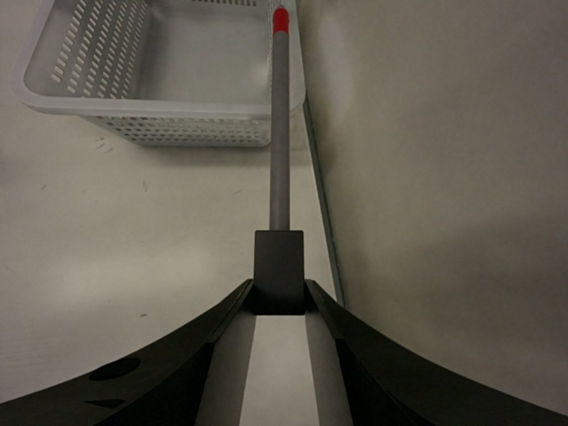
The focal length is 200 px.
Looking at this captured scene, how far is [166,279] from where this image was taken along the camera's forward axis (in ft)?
0.768

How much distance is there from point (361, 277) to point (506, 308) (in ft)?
0.496

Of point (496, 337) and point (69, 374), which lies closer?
point (496, 337)

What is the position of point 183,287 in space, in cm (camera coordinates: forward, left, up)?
(23.3, 11.8, -8.8)

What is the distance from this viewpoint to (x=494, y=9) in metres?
0.097

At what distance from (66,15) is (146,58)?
0.116 metres

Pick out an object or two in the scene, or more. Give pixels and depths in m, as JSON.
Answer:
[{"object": "grey rod", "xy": [278, 287], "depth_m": 0.098}, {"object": "plastic laundry basket", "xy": [212, 47], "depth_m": 0.345}]

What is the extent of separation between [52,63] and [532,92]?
1.199 ft

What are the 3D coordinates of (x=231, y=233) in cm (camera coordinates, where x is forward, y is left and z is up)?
(25.7, 6.8, -2.7)

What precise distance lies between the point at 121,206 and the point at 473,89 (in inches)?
13.72

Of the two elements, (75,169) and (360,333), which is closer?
(360,333)

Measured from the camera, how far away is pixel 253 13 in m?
0.367

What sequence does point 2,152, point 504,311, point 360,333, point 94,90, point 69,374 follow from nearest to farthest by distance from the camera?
point 360,333 → point 504,311 → point 69,374 → point 94,90 → point 2,152

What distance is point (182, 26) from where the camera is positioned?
35.3cm

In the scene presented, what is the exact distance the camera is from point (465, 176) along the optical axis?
116 mm

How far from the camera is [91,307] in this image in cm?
21.9

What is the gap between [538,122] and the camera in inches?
3.36

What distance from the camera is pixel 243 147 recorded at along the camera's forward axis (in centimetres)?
29.6
